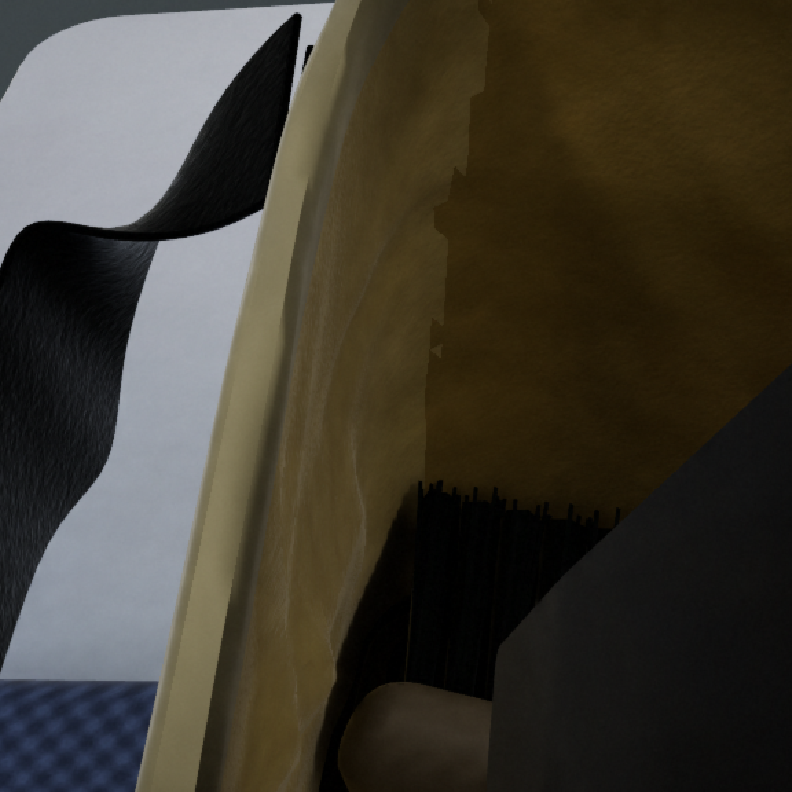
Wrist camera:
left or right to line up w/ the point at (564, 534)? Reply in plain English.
Aligning the TCP with the point at (564, 534) requires a shift to the right.
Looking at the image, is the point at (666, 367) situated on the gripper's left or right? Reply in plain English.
The point at (666, 367) lies to the gripper's right.
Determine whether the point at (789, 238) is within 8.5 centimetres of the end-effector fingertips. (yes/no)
No
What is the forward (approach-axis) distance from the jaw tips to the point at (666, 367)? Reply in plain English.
Looking down the gripper's axis, the fingertips are behind the point at (666, 367) by 14.5 centimetres.
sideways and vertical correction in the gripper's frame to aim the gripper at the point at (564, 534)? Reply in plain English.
To center the point at (564, 534) on the tool axis, the gripper moves 5.6 centimetres right and 4.9 centimetres down.
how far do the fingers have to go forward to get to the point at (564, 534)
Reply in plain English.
In the gripper's forward direction, the gap from the tips to the point at (564, 534) measures 12.7 centimetres.
